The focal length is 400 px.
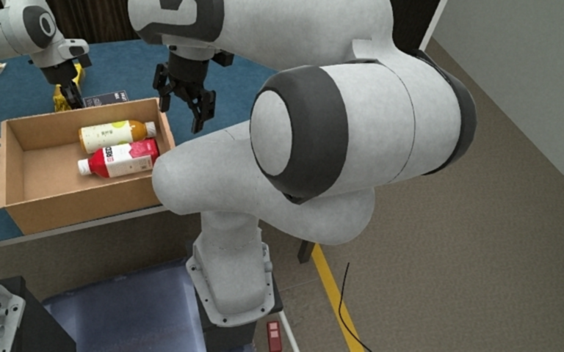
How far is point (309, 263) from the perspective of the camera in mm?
1746

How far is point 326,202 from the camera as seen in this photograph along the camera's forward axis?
0.384 m

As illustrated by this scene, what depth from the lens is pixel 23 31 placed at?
32.60 inches

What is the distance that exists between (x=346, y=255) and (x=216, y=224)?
1.184 metres

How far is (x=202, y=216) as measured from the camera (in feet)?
2.403

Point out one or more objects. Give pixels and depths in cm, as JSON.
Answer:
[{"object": "red juice bottle", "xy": [130, 163], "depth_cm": 100.2}]

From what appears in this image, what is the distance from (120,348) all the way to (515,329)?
60.22 inches

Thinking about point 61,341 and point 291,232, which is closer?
point 291,232

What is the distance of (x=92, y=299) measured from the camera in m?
1.273

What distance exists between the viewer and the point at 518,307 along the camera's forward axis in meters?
1.739

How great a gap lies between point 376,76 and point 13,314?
32.10 inches

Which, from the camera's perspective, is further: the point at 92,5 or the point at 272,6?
the point at 92,5

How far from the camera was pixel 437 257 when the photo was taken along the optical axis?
1847 millimetres

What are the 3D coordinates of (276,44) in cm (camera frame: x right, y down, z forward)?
(-0.5, -12.8, 39.3)

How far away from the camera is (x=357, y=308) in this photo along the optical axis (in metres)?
1.647

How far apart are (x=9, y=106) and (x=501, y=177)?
2.260 meters

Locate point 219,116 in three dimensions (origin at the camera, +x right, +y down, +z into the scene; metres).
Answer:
(-0.186, -0.177, 1.212)

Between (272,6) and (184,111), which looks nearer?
(272,6)
